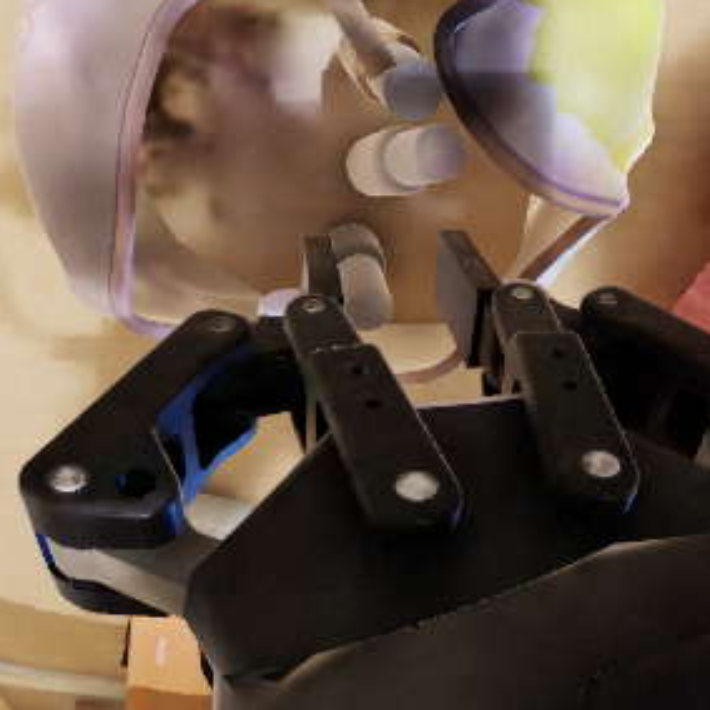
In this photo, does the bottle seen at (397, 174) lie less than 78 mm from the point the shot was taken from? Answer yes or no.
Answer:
No
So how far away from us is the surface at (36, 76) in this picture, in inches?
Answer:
5.5 in
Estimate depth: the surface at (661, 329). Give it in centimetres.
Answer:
11.9 cm
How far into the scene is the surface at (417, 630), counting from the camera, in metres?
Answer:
0.048 m
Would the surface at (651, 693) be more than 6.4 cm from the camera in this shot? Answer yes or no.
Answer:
No
